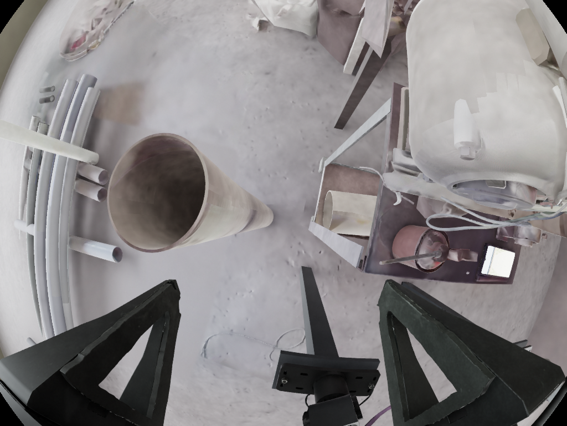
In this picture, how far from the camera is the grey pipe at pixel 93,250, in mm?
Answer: The camera is 1243 mm from the grey pipe at pixel 93,250.
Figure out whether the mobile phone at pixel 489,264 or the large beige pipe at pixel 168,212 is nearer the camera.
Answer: The nearer one is the large beige pipe.
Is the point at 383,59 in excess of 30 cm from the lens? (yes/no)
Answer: yes
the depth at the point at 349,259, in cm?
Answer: That's 50.5 cm.
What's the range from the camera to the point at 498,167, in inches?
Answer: Close to 4.1 in.
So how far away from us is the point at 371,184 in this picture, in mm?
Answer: Close to 1139 mm.
